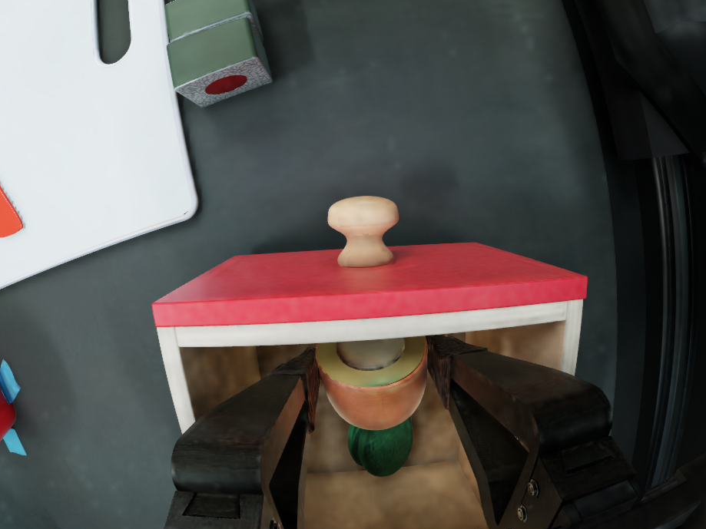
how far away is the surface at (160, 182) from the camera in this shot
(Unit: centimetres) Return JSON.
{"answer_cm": 16.8}
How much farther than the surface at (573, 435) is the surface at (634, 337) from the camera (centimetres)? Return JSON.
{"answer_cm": 13.6}
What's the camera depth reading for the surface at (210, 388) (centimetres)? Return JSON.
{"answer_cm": 10.7}
